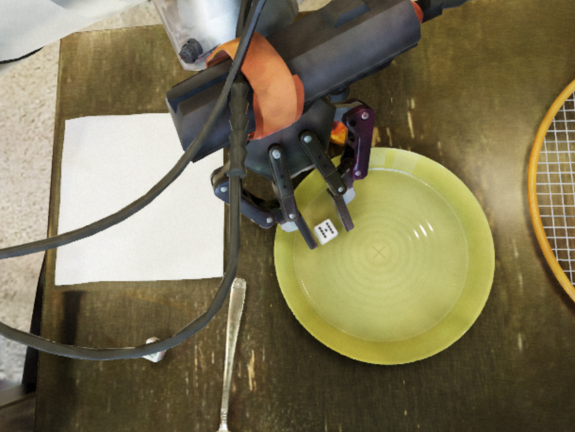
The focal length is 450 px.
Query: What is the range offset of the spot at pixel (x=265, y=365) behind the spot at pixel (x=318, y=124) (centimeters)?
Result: Relative to the camera, the spot at pixel (x=265, y=365) is deeper than the spot at pixel (x=318, y=124) by 7.2 cm.
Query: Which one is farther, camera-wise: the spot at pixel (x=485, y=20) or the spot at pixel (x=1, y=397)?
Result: Checking the spot at pixel (x=485, y=20) against the spot at pixel (x=1, y=397), the farther from the camera turns out to be the spot at pixel (x=1, y=397).
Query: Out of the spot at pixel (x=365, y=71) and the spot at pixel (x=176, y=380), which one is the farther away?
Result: Comparing the spot at pixel (x=176, y=380) and the spot at pixel (x=365, y=71), the more distant object is the spot at pixel (x=176, y=380).
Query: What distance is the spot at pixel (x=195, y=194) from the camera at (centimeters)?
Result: In camera coordinates, the spot at pixel (x=195, y=194) has a depth of 43.1 cm.
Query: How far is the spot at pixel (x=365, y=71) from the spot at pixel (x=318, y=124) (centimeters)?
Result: The Euclidean distance from the spot at pixel (x=365, y=71) to the spot at pixel (x=318, y=124) measures 10.0 cm.
